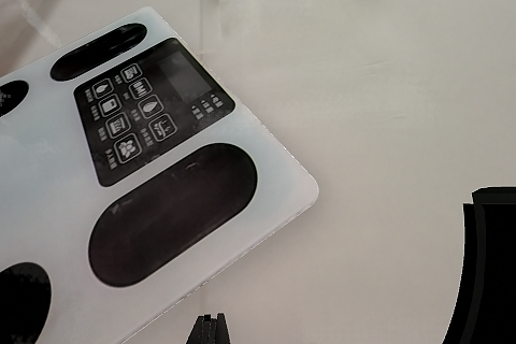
### The spot at pixel (155, 74) sideways from the fingers: how far?
Left 2 inches.

### Should you shift left or right to be lined up with the spot at pixel (166, 89)?
Left.

### In camera terms, does the TCP go up or down to point at the spot at pixel (166, 89)?
Up.

### How far ahead, along the approach direction, is the spot at pixel (155, 74) from the gripper fingers?
4 inches.

### Would the jaws have to travel up or down in the wrist-cam image to be aimed directly at the spot at pixel (155, 74)?
Up.

### how far ahead of the gripper tips is the spot at pixel (166, 89) along its axis
4 inches.

